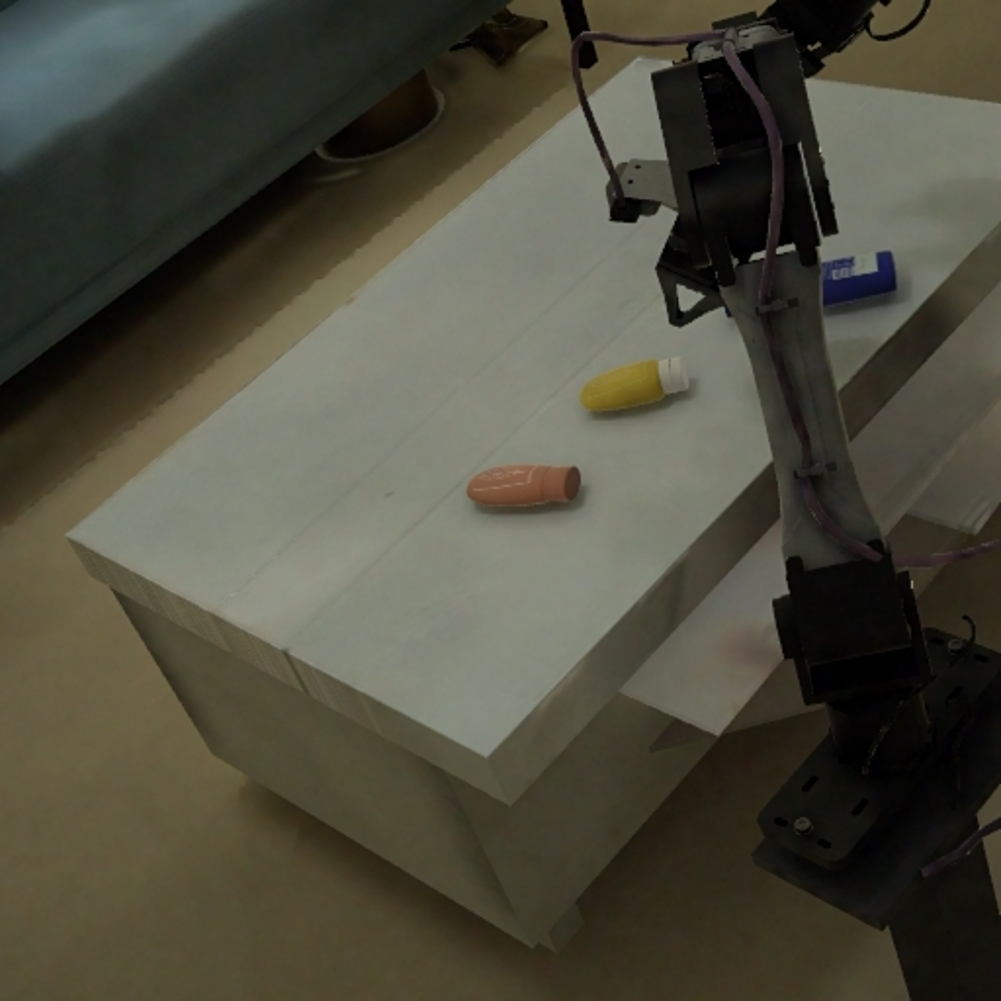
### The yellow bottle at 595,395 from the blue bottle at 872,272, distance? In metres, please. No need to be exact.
Approx. 0.3 meters.

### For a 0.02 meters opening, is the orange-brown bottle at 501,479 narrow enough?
Nope.

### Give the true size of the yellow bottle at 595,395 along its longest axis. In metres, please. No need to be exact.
Approx. 0.1 meters.

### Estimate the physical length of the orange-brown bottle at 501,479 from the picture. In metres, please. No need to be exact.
Approx. 0.1 meters.

